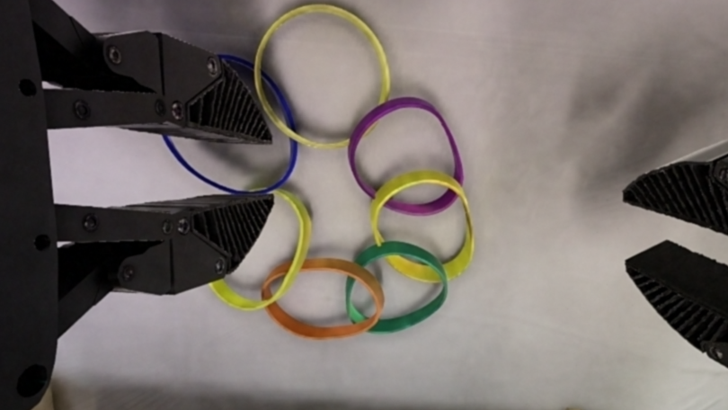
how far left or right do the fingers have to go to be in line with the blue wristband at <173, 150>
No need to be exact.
4 cm to the left.
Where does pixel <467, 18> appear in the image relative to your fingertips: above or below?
Above.
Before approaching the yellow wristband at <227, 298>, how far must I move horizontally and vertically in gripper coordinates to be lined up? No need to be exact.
4 cm to the left / 8 cm down.
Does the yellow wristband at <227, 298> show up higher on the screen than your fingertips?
No.
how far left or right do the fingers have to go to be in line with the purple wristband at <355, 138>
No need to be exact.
4 cm to the right.
